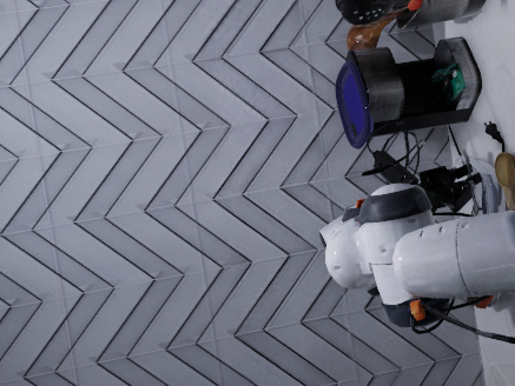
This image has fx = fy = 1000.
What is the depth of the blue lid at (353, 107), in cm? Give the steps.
Physical span ~ 17.2 cm
Endpoints: (342, 66), (363, 145)
Span in pixels = sqrt((363 - 342)**2 + (145 - 66)**2) = 82 px
Distance = focal length * physical span / span in pixels = 1000 * 17.2 / 82 = 209.8 cm
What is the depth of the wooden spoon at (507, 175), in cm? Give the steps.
Physical span ~ 10.9 cm
Endpoints: (507, 152), (507, 205)
Span in pixels = 205 - 152 = 53 px
Distance = focal length * physical span / span in pixels = 1000 * 10.9 / 53 = 205.7 cm
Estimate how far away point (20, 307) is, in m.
2.062
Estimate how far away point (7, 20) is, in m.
2.055
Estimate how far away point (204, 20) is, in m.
2.147
